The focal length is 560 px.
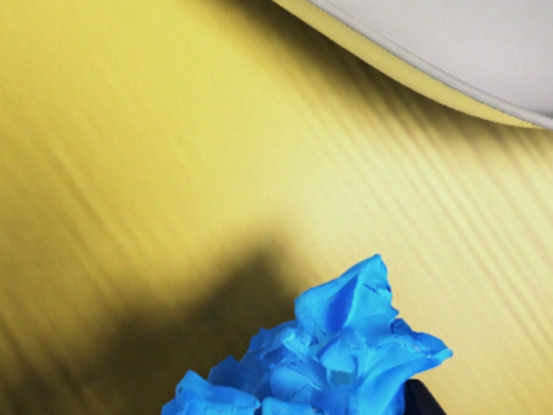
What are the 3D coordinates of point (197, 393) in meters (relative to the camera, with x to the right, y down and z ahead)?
(-0.012, 0.027, 0.083)

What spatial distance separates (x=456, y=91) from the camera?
0.098m

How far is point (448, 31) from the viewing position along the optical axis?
0.137 meters

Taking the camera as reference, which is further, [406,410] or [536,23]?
[536,23]

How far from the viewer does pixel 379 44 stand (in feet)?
0.329

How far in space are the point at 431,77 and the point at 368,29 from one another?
0.014m

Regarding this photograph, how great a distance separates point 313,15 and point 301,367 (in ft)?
0.227

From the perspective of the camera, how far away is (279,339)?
0.315 ft

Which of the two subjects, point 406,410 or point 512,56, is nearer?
point 406,410

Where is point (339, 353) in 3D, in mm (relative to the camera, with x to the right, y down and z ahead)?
(10, 23, 90)

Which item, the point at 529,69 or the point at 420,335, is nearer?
the point at 420,335

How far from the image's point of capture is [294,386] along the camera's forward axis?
94 millimetres

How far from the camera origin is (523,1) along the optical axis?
0.137 meters

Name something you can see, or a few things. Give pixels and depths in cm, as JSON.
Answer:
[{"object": "crumpled bright blue paper", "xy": [355, 366], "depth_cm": 9.2}]

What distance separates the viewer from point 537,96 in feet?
0.455

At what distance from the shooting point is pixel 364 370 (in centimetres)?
9.0

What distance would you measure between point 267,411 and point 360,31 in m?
0.066
